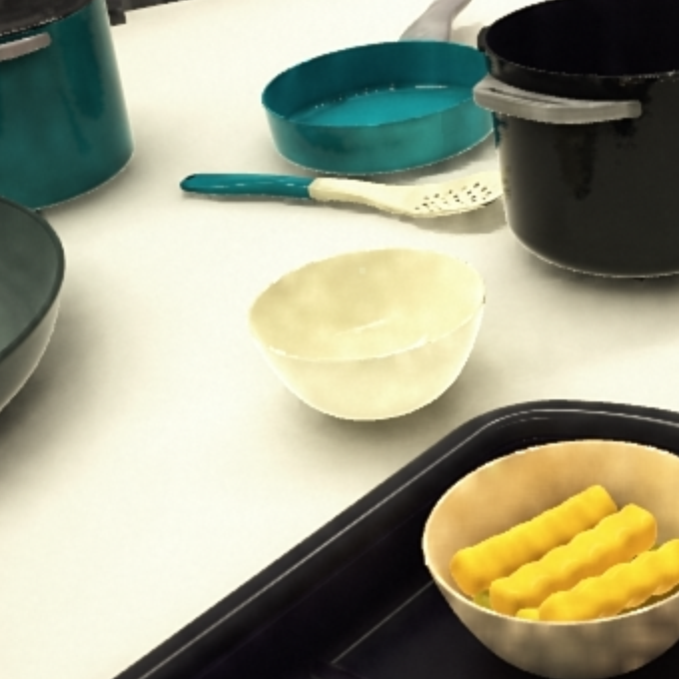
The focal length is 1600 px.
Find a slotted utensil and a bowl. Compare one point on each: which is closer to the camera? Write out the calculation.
Slotted utensil: pixel (426, 198), depth: about 70.2 cm
Bowl: pixel (406, 314), depth: about 58.4 cm
Comparison: 58.4 < 70.2
Answer: bowl
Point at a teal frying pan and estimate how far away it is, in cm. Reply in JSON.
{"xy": [352, 118], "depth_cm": 79.0}
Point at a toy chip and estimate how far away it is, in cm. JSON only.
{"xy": [598, 600], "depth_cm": 39.9}
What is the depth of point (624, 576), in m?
0.405
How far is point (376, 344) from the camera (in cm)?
58.4
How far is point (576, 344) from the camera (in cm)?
58.6
